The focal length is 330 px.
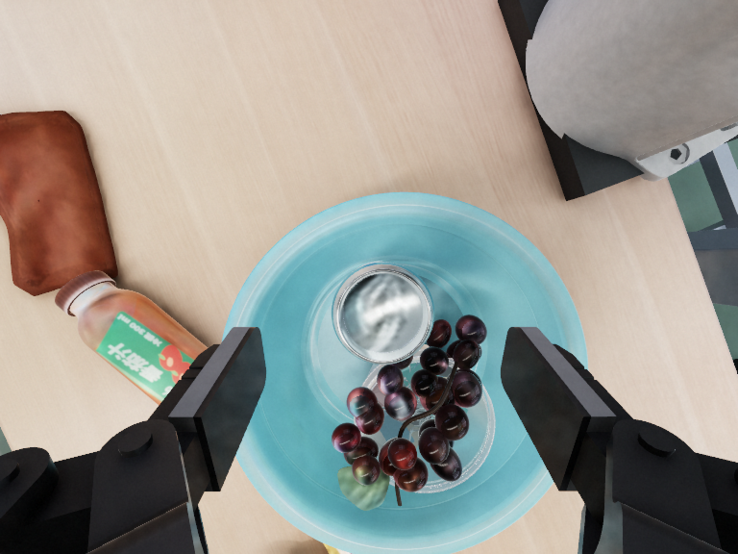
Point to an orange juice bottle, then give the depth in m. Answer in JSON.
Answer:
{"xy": [152, 339], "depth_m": 0.243}

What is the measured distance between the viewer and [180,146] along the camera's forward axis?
0.278 metres

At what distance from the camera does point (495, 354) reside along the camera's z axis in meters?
0.267

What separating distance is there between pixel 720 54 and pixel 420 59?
0.604 ft

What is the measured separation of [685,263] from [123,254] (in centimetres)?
47.4

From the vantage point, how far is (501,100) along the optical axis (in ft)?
0.901

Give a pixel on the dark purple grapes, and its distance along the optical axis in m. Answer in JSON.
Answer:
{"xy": [444, 404], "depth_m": 0.196}

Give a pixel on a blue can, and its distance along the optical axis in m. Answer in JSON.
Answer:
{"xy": [363, 311], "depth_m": 0.172}

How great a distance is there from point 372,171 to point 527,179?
0.129 m

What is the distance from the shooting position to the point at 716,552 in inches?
1.56

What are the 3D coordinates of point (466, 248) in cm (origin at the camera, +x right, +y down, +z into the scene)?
(6.7, -1.9, 22.8)

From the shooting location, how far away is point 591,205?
279mm

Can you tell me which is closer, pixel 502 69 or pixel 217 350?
pixel 217 350

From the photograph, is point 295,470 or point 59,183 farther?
point 59,183

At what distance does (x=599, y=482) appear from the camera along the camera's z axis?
64 mm

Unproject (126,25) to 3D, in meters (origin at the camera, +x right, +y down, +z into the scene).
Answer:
(-0.198, -0.205, 0.273)

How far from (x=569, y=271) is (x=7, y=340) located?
0.483 metres

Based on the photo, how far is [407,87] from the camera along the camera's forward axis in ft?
0.900

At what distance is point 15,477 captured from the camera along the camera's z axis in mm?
53

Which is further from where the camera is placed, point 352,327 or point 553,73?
point 553,73
